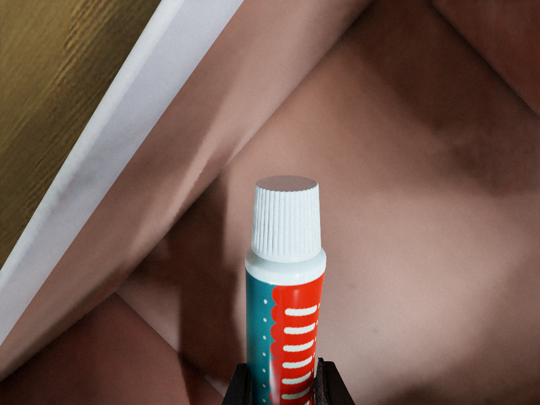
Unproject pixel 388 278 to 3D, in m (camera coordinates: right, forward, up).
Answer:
(0.047, 0.135, -0.030)

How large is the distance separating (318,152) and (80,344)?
0.435ft

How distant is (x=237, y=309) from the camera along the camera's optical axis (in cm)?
16.0

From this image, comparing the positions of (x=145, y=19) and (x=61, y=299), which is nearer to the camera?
(x=61, y=299)

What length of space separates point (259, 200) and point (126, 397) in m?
0.126

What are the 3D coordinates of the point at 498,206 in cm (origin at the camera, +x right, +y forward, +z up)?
(7.8, 11.6, -0.2)

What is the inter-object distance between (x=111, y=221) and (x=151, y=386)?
117mm

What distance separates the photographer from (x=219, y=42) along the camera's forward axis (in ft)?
0.162

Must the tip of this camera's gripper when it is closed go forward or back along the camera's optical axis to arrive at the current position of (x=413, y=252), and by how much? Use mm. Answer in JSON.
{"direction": "forward", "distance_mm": 21}

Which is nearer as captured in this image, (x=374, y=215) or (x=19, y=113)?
(x=374, y=215)

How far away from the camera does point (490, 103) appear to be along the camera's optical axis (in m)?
0.107

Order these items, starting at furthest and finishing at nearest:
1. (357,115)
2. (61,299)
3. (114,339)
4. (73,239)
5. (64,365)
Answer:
(114,339), (64,365), (357,115), (61,299), (73,239)

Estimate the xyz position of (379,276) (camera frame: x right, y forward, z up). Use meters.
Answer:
(0.044, 0.136, -0.029)

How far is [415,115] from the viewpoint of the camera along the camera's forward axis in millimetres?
114

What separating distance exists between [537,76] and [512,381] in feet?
0.386

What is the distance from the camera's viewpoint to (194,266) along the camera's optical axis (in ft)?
0.522

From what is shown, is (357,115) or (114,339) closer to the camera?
(357,115)

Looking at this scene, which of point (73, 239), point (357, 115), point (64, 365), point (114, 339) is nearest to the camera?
point (73, 239)

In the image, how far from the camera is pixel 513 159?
0.362ft

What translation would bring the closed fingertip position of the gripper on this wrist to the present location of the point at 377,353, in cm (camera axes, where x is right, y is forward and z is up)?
(4.2, 4.0, -1.6)

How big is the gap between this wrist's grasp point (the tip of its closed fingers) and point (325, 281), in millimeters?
43

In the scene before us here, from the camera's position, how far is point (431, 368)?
142 millimetres

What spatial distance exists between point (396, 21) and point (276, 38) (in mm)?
62

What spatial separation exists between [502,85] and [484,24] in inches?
1.12

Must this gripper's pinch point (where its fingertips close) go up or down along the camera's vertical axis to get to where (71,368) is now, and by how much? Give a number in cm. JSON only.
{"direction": "down", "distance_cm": 2.0}

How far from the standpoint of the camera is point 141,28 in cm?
13.3

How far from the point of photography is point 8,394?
123 mm
